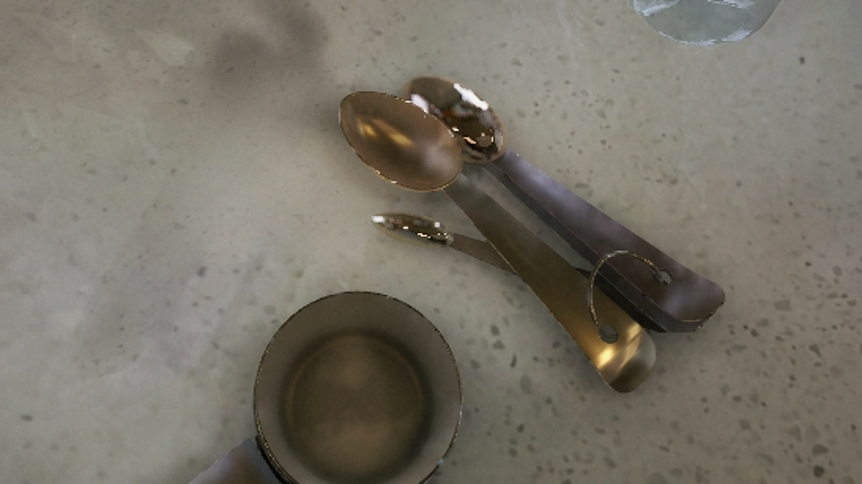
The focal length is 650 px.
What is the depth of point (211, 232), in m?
0.234
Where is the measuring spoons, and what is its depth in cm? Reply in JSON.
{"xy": [431, 123], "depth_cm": 24.3}
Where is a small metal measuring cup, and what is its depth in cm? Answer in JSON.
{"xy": [361, 379], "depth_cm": 20.0}
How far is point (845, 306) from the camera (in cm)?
22.1
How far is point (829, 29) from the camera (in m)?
0.287
